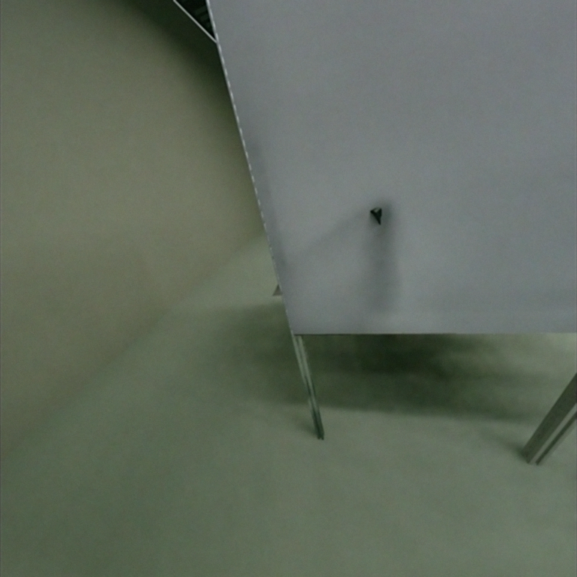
The distance between the lens and pixel 295,0 is 0.30 meters.
Relative to the camera, pixel 202,559 sits at a depth of 0.72 meters.
Seen from the camera, of pixel 203,358 and pixel 332,233 the further one is pixel 203,358.
Relative to the camera, pixel 460,65 sits at a depth of 0.30 meters.
